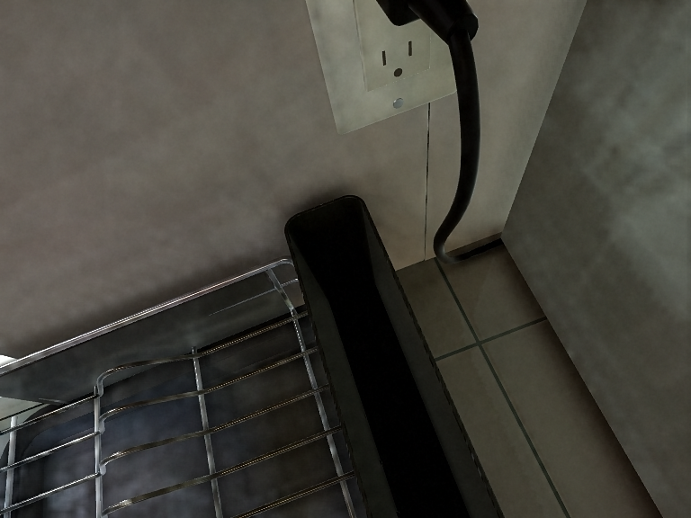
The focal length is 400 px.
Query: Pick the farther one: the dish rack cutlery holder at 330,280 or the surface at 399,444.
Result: The dish rack cutlery holder at 330,280
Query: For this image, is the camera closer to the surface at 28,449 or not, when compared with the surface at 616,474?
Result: No
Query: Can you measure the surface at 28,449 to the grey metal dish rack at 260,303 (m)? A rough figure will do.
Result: Approx. 0.23 m
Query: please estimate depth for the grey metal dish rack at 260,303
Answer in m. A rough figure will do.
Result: Approx. 0.31 m
